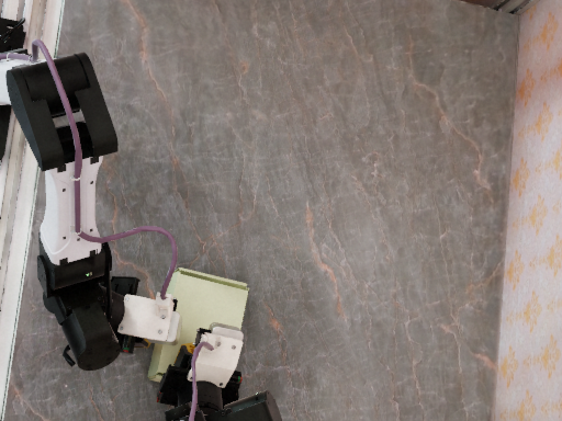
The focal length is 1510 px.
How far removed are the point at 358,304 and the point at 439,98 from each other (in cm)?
34.7

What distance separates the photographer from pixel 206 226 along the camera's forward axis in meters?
2.125

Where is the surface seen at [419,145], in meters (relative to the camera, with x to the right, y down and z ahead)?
(0.207, -0.097, 2.251)

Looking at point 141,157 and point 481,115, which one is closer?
point 141,157

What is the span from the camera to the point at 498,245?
2256 millimetres

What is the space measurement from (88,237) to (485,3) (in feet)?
2.978

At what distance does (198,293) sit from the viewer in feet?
6.754

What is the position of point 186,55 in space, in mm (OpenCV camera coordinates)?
(-136, -223, 2170)

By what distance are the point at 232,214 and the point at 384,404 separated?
0.346 metres

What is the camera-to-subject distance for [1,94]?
186.0 centimetres

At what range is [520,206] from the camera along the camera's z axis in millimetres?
2236

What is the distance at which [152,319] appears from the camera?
6.387 feet

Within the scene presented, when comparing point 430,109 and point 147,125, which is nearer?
point 147,125

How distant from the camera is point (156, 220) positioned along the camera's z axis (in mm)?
2105

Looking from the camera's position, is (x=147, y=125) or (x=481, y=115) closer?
(x=147, y=125)

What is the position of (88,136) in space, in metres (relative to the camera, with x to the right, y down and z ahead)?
(-0.216, -0.083, 1.698)

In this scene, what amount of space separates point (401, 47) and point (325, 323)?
0.442m

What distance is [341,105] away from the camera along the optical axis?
2.226 meters

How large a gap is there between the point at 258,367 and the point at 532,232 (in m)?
0.444

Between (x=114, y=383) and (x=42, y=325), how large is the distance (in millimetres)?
125

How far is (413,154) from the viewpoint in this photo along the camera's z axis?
2.245 meters
